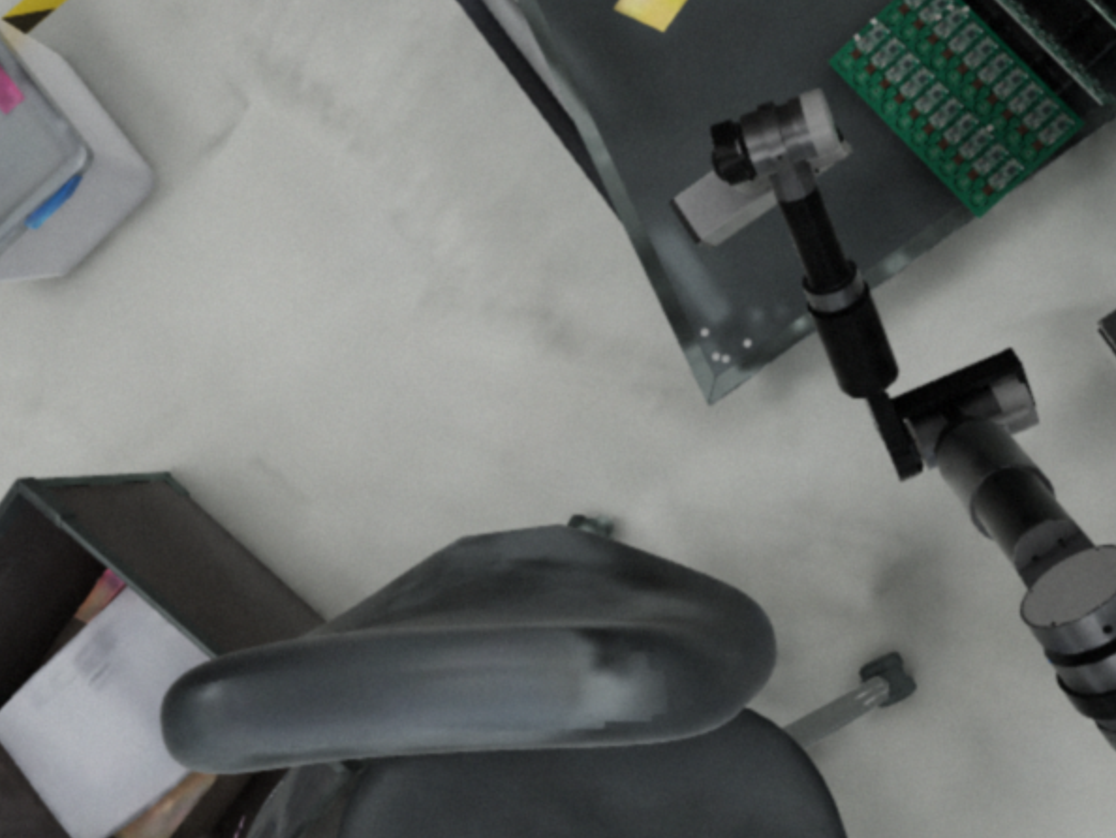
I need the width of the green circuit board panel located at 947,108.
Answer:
Just about 0.13 m.
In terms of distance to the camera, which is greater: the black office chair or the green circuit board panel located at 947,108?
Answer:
The green circuit board panel lies farther out.
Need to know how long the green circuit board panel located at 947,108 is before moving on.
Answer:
It's about 0.22 m long.
